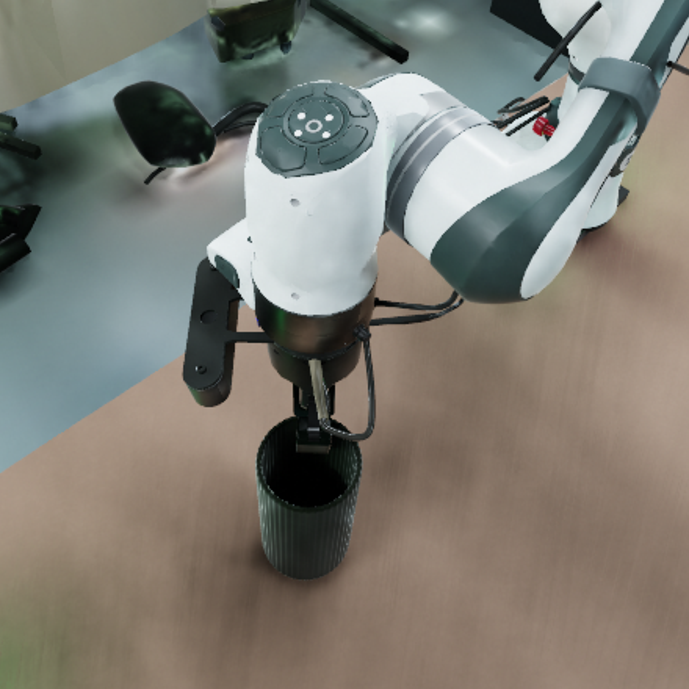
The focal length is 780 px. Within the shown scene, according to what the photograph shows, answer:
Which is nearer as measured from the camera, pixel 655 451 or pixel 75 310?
pixel 655 451

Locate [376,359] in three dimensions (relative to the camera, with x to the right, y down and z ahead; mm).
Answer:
(41, 18, 995)

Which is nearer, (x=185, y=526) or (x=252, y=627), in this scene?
(x=252, y=627)

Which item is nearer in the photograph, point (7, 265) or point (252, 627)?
point (252, 627)

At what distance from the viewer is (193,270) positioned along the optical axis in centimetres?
197.6

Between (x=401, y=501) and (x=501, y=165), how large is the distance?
1.701 feet

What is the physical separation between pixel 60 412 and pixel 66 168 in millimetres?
762

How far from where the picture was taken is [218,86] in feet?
7.771

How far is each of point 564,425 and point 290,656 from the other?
0.417 m

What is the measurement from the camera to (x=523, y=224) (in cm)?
44.6

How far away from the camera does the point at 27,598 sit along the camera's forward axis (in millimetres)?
819

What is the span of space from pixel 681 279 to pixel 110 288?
134.9 centimetres

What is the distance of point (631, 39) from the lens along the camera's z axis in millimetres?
448

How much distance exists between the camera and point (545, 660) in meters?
0.808

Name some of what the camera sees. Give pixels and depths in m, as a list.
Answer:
- dark vase [317,484]: 0.849 m

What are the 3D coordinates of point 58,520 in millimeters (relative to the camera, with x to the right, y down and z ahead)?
(-305, 187, 863)

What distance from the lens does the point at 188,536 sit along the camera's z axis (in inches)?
33.87

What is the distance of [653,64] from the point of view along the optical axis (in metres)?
0.448
